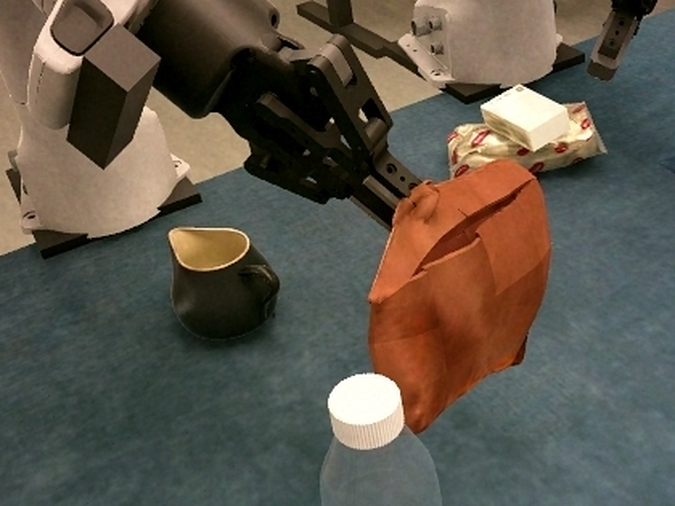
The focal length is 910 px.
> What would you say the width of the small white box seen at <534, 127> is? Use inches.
Roughly 3.1 in.
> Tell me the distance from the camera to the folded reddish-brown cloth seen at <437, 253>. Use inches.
Roughly 19.4 in.
